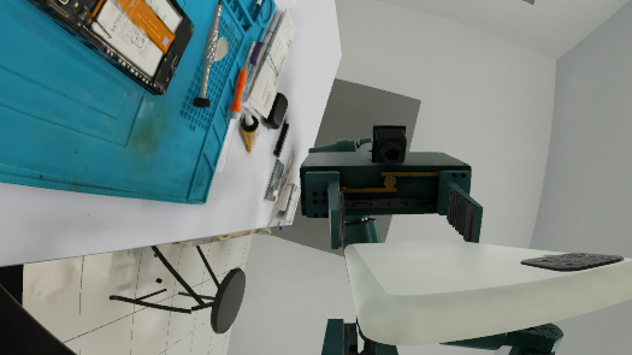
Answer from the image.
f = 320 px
How should I move, left or right, to get my gripper in line with the silver screwdriver at (213,41)? Left.
camera image wise should i go up or down to be aiming at the silver screwdriver at (213,41) Up.
Still short of the silver screwdriver at (213,41) after the jaws advance 10 cm straight ahead? Write 1 for yes and 0 for no. 1
